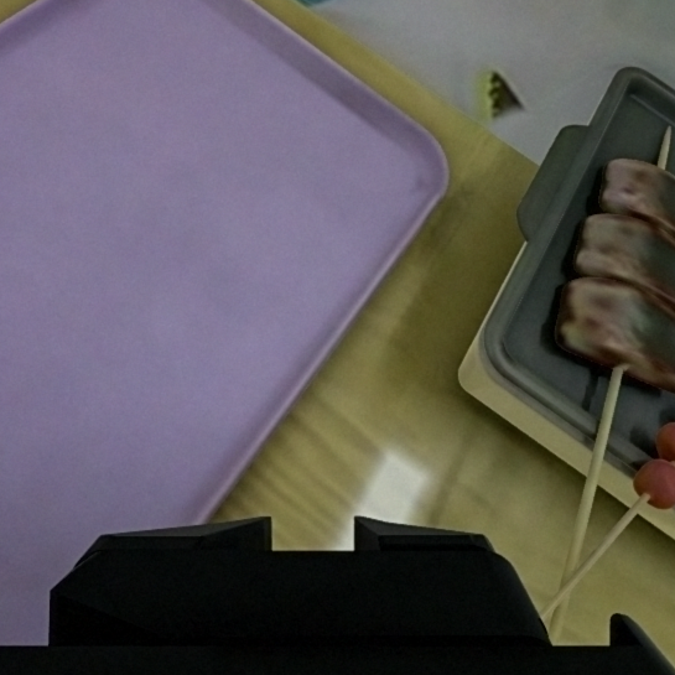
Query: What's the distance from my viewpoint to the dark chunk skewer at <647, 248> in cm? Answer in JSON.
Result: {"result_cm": 25.3}
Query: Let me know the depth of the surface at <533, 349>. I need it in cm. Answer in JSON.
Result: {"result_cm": 24.4}
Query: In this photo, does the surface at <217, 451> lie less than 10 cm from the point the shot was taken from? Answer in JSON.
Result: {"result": false}
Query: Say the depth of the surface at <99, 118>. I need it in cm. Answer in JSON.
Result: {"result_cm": 29.3}
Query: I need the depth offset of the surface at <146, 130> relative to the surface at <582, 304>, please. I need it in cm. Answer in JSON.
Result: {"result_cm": 5.7}
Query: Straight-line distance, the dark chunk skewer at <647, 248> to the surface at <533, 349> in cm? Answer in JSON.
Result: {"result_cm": 6.7}
